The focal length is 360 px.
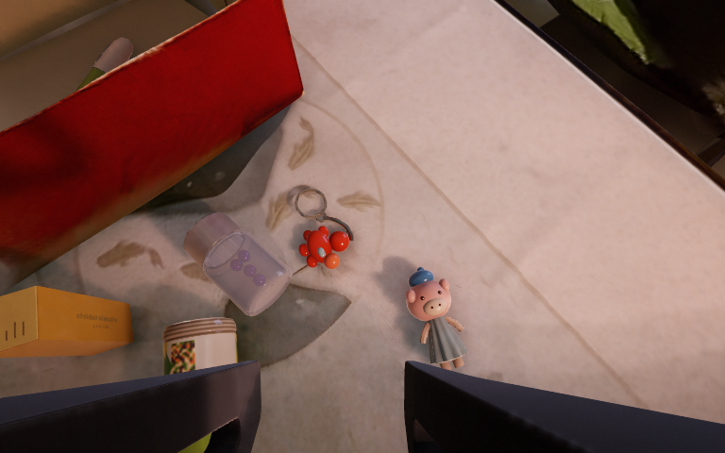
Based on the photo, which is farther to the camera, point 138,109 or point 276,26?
point 276,26

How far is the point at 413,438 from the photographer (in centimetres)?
7.2

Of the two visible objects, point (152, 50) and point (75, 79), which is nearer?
point (152, 50)

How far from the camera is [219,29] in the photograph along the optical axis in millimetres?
218

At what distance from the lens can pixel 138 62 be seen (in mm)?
201

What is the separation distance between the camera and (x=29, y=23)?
324 mm

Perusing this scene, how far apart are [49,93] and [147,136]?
0.165m

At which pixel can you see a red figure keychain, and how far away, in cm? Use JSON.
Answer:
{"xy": [318, 250], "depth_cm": 25.6}

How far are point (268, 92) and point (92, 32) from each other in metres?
0.206

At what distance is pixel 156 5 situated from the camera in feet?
1.154

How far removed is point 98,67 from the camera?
0.305 metres

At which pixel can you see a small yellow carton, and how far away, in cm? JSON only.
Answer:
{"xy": [59, 318], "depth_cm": 19.4}

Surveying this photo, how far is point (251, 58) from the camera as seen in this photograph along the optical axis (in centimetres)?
25.0

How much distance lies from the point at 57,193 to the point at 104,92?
0.081 metres

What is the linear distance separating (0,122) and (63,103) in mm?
194

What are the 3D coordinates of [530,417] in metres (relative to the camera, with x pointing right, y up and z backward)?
(0.014, -0.016, -0.030)

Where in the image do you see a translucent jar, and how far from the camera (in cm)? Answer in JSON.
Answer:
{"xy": [232, 267], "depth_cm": 22.6}

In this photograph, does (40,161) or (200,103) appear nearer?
(40,161)

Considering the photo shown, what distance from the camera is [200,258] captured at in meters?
0.236

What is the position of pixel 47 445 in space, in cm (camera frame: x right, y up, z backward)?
(-2.7, -1.9, -3.1)
